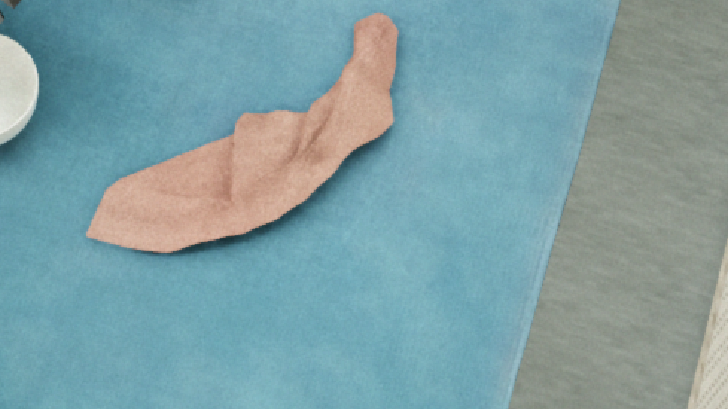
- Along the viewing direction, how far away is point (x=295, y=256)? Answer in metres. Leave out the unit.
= 1.56
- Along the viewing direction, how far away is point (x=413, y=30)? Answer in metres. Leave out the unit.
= 1.67
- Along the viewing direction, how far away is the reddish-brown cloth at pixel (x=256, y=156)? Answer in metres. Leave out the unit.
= 1.58
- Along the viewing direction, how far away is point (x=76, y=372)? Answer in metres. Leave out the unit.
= 1.50
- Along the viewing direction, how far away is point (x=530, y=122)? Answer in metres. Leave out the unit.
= 1.63
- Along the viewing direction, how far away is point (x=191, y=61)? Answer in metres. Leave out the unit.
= 1.64
